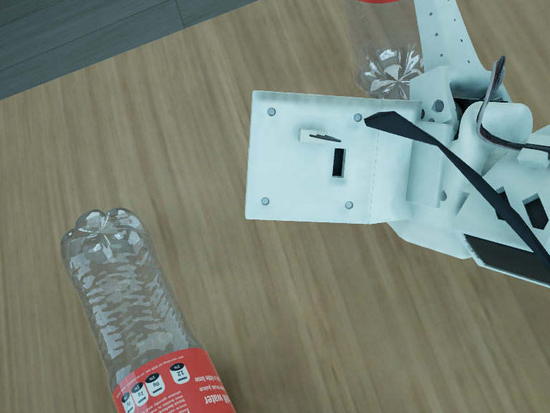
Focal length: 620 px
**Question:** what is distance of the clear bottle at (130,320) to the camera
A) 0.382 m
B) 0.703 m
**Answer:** A

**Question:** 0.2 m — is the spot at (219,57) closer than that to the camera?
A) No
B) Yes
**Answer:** A

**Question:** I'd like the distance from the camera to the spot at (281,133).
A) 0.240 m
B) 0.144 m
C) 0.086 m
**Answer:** A

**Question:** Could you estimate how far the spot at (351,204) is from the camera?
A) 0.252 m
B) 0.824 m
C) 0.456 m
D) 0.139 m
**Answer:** A

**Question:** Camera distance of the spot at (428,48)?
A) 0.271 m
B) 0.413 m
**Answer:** A

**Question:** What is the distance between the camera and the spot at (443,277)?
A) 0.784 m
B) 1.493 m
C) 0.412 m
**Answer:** C

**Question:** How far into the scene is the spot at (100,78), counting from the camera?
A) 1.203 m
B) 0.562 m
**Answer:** B

